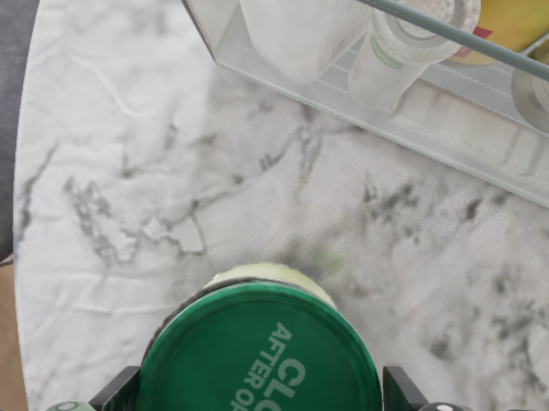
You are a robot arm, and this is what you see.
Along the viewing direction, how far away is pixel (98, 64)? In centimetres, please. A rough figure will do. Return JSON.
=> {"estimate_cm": 23}
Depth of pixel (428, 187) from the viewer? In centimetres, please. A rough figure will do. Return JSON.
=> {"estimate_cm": 23}
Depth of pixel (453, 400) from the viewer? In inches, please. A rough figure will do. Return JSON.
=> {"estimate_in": 9}
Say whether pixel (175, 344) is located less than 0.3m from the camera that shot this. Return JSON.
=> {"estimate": true}
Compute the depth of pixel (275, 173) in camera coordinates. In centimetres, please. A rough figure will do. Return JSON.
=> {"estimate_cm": 23}
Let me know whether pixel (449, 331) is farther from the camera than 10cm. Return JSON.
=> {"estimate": true}
